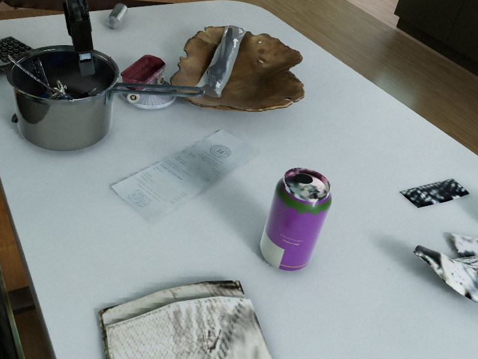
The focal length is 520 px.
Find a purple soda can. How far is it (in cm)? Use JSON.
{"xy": [296, 196], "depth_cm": 59.2}
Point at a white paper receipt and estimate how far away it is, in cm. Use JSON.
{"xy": [183, 170], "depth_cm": 79.7}
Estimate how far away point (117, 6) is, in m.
1.215
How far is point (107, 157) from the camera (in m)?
0.812
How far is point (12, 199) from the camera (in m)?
0.720
